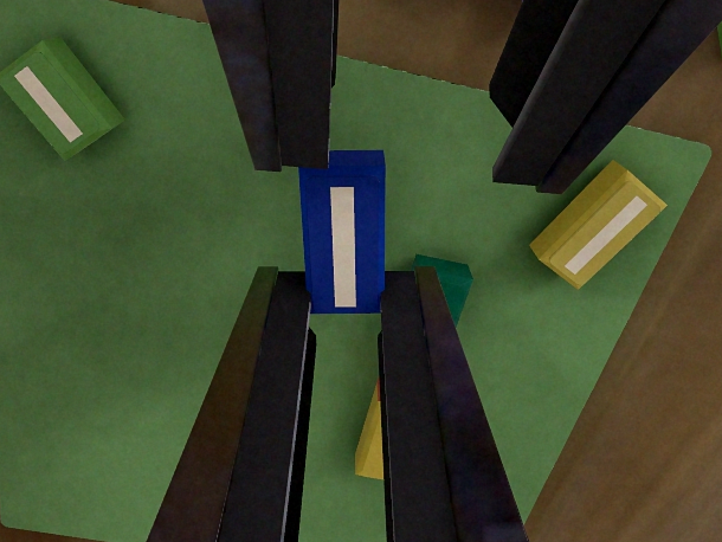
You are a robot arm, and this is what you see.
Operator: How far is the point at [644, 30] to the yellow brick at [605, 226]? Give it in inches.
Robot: 3.8
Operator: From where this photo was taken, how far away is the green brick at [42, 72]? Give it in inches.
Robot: 5.4
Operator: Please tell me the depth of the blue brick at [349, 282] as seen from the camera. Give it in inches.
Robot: 4.6
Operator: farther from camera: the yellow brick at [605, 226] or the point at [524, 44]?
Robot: yellow brick at [605, 226]
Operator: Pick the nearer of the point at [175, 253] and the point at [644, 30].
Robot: point at [644, 30]
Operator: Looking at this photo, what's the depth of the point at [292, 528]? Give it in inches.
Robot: 3.6
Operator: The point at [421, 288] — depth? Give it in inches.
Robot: 4.7
